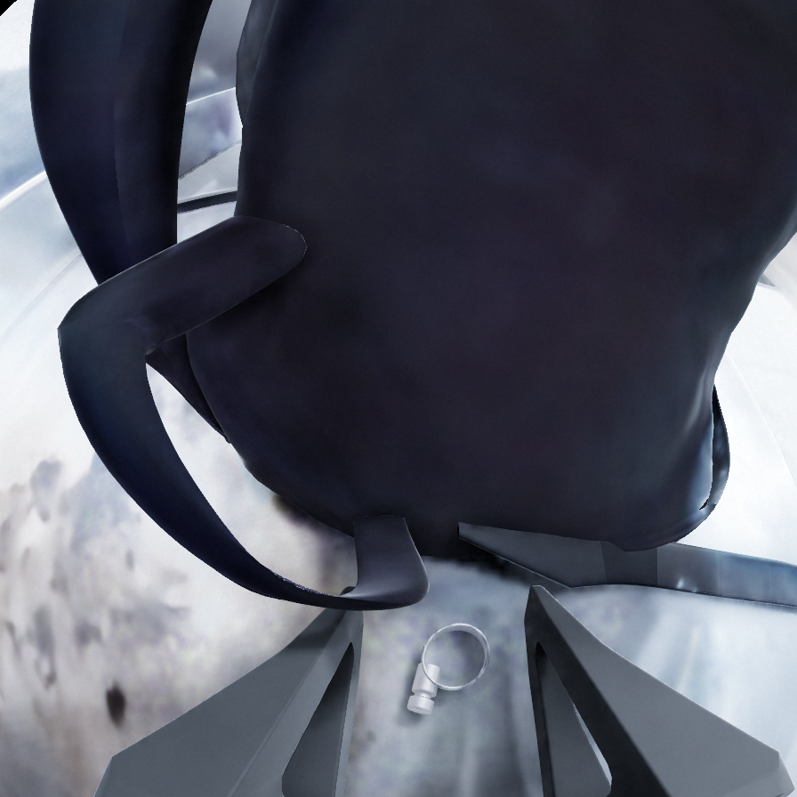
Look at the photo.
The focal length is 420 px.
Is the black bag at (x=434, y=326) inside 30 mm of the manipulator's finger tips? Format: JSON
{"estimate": false}
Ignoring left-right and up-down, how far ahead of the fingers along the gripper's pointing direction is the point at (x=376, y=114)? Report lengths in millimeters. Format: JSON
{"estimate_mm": 16}
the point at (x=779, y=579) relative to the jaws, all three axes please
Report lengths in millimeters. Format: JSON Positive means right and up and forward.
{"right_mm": 127, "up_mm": -11, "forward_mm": 6}
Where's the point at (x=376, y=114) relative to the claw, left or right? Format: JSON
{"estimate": "left"}
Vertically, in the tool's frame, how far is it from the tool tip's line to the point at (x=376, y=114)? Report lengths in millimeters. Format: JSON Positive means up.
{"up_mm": 117}
